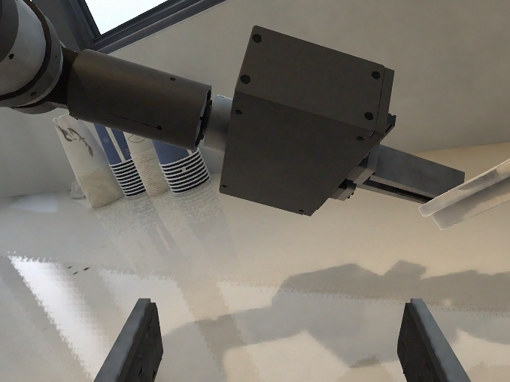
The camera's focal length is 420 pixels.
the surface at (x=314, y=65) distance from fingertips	5.7 in.
